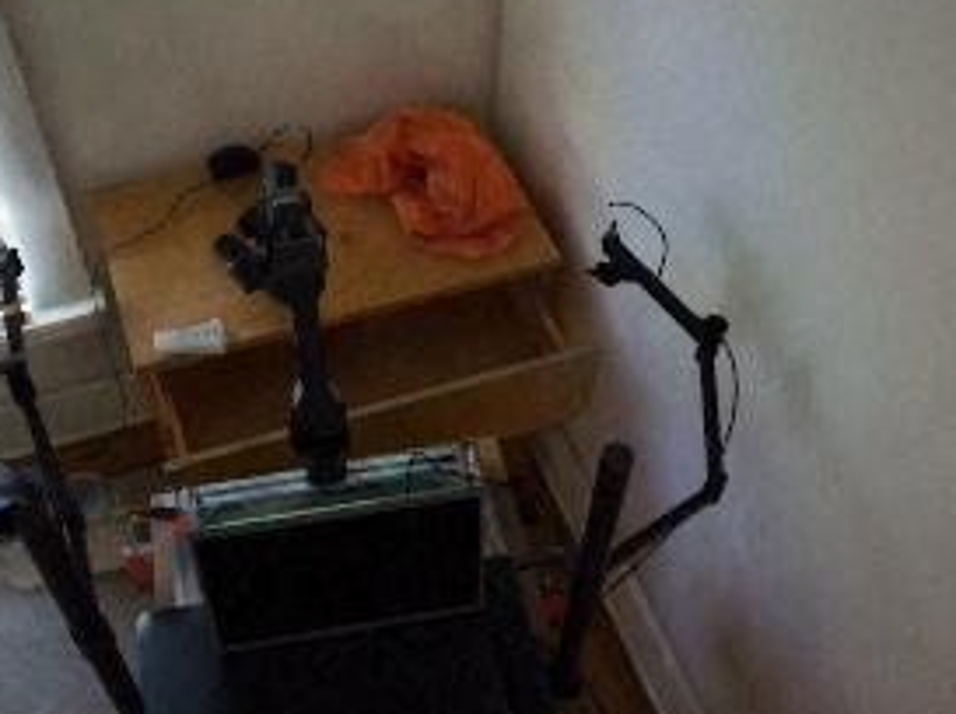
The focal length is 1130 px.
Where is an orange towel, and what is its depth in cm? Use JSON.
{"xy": [449, 162], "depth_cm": 210.8}
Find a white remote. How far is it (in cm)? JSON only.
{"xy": [173, 341], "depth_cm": 196.9}
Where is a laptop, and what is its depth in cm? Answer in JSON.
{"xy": [376, 691], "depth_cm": 142.2}
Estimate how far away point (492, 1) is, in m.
2.25
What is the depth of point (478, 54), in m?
2.34
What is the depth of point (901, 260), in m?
1.26
